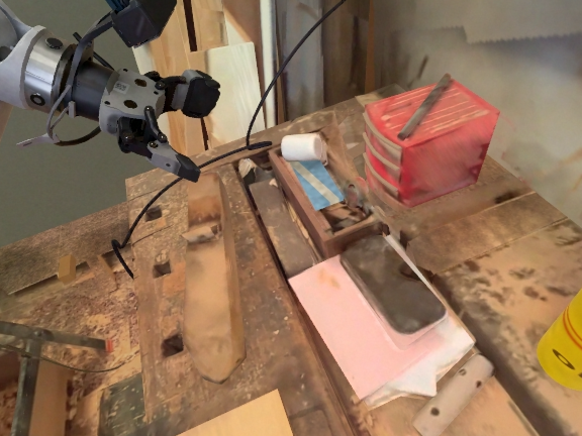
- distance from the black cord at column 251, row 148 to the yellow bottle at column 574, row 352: 62.2 centimetres
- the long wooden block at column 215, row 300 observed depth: 47.6 centimetres
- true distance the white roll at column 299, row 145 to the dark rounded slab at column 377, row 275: 29.5 centimetres
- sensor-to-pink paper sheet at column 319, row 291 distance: 53.5 centimetres
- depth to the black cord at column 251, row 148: 75.4 centimetres
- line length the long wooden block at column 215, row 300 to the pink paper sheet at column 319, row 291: 15.8 centimetres
